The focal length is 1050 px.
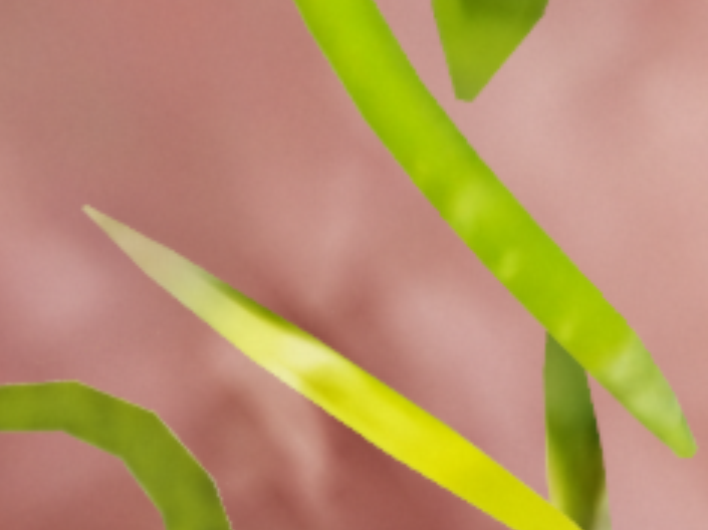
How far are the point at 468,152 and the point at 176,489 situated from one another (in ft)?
0.273

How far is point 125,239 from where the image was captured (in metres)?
0.202

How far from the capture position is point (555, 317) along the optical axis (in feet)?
0.645

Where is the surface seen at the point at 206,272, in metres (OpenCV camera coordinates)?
(-0.029, 0.001, 0.204)

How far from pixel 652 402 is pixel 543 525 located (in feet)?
0.104

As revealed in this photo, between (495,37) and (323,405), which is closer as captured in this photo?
(495,37)

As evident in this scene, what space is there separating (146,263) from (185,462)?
0.210ft

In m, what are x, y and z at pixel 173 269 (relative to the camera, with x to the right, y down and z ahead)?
(-0.035, 0.001, 0.202)

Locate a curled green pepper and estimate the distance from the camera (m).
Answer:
(200, 513), 0.146 m

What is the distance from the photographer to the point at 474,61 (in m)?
0.183

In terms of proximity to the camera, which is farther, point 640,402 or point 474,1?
point 640,402

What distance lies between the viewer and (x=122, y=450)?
14.6cm

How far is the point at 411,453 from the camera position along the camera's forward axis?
0.206 meters

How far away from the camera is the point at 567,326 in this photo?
0.197 m

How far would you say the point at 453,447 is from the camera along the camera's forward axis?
206 mm

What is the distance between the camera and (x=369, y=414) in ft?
0.672

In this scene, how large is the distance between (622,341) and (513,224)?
1.17 inches

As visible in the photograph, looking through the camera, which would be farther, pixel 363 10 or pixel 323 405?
pixel 323 405
